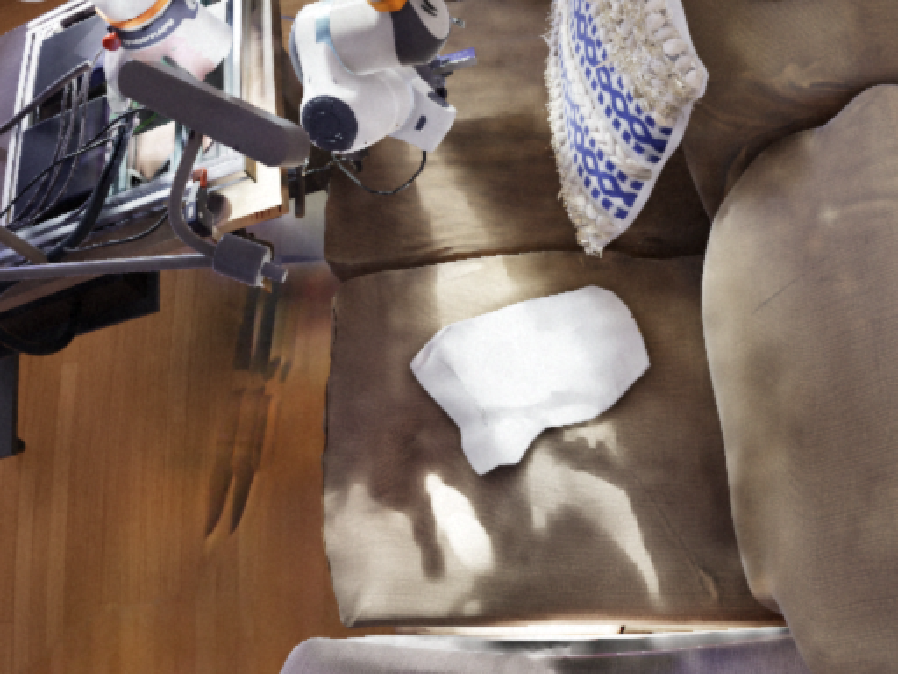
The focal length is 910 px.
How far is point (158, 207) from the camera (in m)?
1.252
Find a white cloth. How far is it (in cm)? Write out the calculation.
Pixel: (549, 381)
Opposite edges: (447, 414), (629, 309)
Apparent size = √((629 - 447)² + (414 - 309)²) = 210 px
Real size ≈ 30.1 cm
Depth = focal length · real size / apparent size = 910 · 30.1 / 210 = 130.4 cm
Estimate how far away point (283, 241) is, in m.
2.065
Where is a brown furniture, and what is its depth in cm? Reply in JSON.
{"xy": [877, 283], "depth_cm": 84.7}
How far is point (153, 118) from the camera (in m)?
1.234
